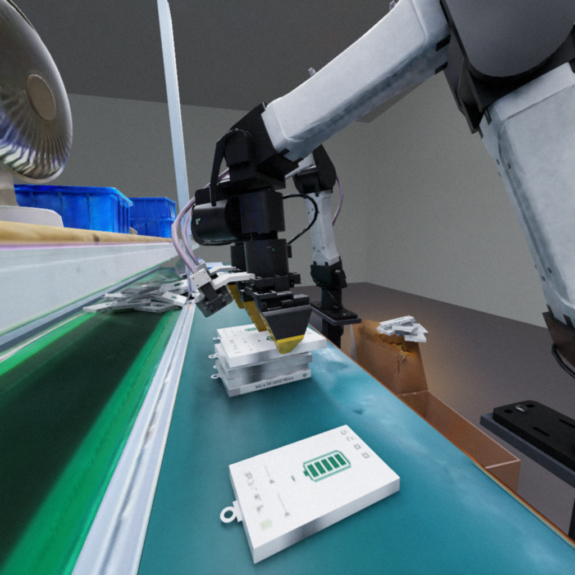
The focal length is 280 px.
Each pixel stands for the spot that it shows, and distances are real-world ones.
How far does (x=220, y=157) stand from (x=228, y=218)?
7.4 cm

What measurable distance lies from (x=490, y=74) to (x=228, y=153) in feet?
0.809

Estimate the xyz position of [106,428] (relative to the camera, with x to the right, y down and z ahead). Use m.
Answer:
(-0.232, 0.181, 0.354)

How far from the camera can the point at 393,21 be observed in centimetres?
24.4

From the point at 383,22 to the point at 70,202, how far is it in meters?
0.402

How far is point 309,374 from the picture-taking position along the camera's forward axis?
0.441 m

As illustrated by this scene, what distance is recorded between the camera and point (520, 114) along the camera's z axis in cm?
21.3

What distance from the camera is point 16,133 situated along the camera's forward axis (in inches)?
9.46

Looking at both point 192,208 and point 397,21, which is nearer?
point 397,21

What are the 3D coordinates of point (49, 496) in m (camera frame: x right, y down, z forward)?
(-0.224, 0.197, 0.259)

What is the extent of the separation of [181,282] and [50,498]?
3.250 feet

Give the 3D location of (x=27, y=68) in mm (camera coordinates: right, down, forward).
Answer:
(-232, -195, 246)

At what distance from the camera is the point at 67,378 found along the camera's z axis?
0.489 m

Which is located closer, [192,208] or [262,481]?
[262,481]

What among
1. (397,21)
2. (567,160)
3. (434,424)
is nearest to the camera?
(567,160)

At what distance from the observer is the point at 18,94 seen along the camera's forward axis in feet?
0.779

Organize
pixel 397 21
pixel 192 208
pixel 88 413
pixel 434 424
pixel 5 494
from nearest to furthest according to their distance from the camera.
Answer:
1. pixel 397 21
2. pixel 5 494
3. pixel 88 413
4. pixel 192 208
5. pixel 434 424

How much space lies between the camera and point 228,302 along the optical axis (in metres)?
0.348

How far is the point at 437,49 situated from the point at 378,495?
386 mm

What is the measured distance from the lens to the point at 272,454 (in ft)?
0.877

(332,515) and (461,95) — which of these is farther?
(461,95)

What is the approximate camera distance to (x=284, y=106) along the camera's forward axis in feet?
0.982

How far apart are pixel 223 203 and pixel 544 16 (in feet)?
1.056
